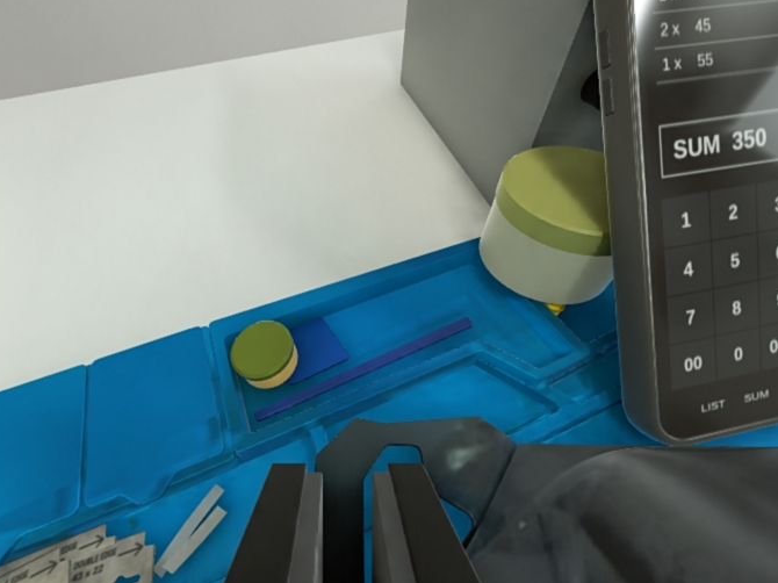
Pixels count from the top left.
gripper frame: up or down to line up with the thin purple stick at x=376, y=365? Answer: up
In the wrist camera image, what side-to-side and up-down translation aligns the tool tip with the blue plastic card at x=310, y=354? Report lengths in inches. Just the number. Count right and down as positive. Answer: -0.5, -0.6
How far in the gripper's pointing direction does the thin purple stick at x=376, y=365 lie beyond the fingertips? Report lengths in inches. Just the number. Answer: 2.8
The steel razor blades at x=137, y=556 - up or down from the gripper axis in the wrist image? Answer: down
